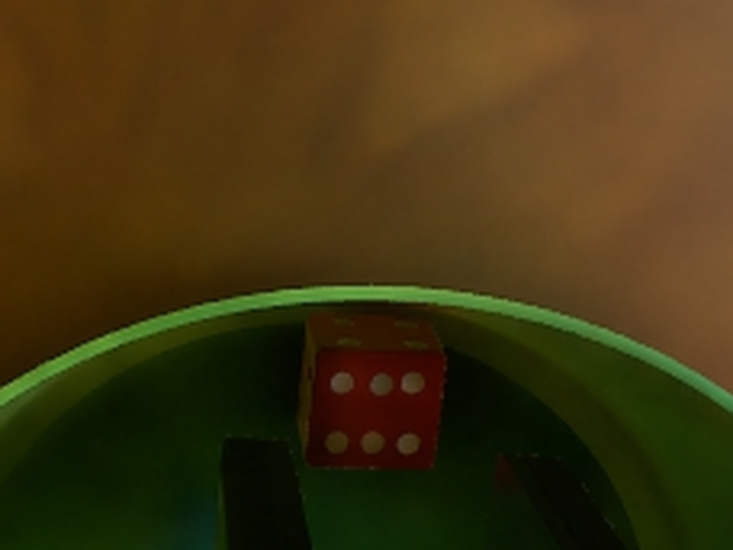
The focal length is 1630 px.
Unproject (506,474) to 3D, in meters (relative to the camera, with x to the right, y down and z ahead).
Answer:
(0.014, 0.020, 0.168)

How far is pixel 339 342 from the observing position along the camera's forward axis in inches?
7.28

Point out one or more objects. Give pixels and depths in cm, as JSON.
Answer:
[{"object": "red die", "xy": [374, 371], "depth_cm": 18.2}]

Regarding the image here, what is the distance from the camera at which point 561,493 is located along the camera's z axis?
162 mm

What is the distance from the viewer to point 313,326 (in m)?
0.190

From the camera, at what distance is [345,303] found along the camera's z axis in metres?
0.193

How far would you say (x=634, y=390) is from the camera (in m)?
0.176

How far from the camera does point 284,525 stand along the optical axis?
14.6 cm

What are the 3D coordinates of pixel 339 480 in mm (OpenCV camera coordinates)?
(-4, 25, 202)

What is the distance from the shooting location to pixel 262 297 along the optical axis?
0.146m

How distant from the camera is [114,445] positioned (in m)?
0.197
